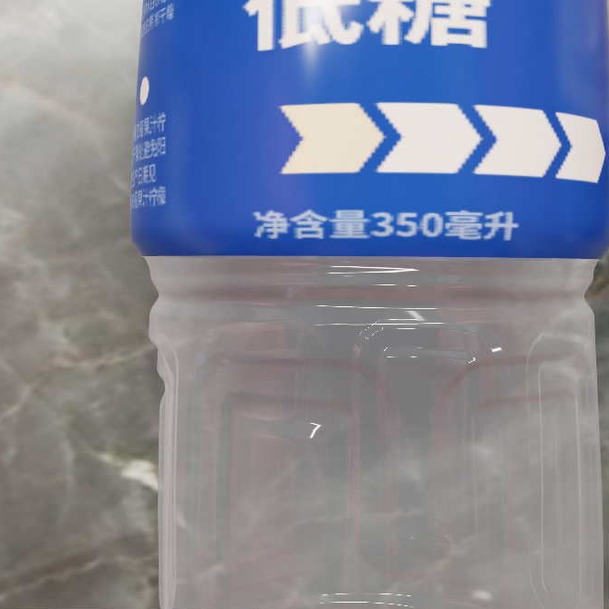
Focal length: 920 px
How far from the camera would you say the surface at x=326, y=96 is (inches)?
3.7 in
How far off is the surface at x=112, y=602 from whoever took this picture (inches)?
6.4 in
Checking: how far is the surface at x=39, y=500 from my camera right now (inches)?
6.4 in
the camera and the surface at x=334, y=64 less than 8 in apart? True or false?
True
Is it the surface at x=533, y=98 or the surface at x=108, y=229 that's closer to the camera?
The surface at x=533, y=98
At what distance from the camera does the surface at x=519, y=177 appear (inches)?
3.8 in
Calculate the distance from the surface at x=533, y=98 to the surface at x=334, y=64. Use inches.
0.9 in
